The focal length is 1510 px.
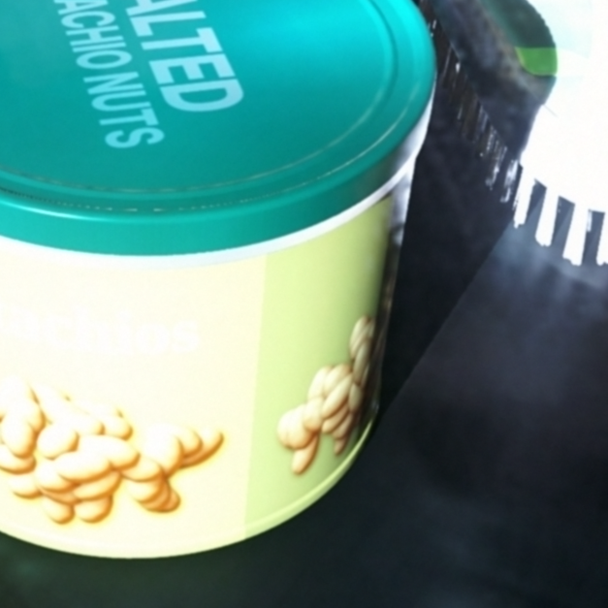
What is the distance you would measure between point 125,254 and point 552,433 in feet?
0.325

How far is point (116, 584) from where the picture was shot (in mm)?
227

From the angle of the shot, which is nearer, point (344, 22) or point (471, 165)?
point (344, 22)

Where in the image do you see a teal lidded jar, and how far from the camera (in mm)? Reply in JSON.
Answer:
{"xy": [98, 411], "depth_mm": 209}

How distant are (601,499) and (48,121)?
0.111 m

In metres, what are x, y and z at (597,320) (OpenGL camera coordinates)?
(0.055, -0.003, -0.282)

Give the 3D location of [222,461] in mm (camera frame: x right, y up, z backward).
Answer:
(-12, -23, -221)

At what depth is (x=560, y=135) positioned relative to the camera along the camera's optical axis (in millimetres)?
279

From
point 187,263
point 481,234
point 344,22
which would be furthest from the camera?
point 481,234

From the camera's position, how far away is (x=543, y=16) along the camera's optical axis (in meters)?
0.308

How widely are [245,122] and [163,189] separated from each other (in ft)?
0.061

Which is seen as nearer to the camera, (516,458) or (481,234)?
(516,458)

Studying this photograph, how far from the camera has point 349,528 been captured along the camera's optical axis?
239 mm

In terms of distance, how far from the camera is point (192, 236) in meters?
0.189

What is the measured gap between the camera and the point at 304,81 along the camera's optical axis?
213 millimetres

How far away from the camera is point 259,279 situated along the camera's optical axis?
0.654 feet

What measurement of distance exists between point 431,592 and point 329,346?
0.142 ft

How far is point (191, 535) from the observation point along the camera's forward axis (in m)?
0.230
